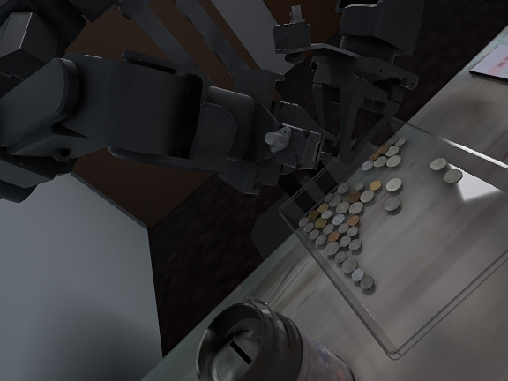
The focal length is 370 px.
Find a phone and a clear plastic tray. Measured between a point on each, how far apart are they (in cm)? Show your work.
Phone: pixel (502, 59), depth ≈ 60.9 cm
Clear plastic tray: pixel (444, 249), depth ≈ 45.5 cm
Difference in the image plane ≈ 32.3 cm
Depth difference = 60.9 - 45.5 = 15.4 cm
Distance = √(difference in the image plane² + depth difference²) = √(32.3² + 15.4²) = 35.8 cm
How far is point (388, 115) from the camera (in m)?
0.39
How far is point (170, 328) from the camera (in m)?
1.83
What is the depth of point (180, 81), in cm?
26.5
